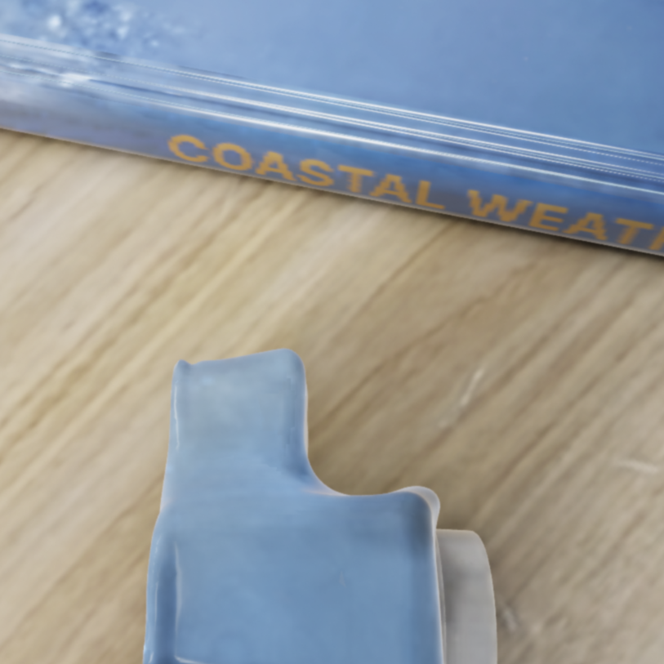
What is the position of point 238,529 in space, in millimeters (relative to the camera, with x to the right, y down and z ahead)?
(-11, 23, 114)

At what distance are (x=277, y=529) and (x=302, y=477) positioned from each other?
12mm

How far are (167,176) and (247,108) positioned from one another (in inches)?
1.14

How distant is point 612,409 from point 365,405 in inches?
1.98

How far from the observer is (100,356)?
0.675ft

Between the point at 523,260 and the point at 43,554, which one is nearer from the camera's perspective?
the point at 43,554

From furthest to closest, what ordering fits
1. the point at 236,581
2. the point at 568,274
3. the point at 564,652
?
the point at 568,274
the point at 564,652
the point at 236,581

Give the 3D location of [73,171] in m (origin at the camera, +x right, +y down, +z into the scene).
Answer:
(-0.058, -0.036, 0.219)

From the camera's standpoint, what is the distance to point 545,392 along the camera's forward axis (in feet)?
0.669

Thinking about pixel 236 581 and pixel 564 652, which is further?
pixel 564 652

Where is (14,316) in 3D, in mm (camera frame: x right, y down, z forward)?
(-69, -3, 209)

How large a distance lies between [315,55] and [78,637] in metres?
0.126

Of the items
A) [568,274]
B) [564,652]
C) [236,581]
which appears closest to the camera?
[236,581]

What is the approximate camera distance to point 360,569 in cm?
11.4

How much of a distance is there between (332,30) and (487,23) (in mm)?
32

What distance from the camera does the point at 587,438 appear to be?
0.201 metres

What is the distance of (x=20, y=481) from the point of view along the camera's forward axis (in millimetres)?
197

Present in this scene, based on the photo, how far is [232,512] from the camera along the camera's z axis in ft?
0.380

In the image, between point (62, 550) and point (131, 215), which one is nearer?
point (62, 550)

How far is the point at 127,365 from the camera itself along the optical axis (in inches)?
8.08

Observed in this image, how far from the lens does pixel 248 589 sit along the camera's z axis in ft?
0.369

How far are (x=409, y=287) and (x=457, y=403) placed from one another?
0.089 ft

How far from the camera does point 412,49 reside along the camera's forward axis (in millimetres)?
203
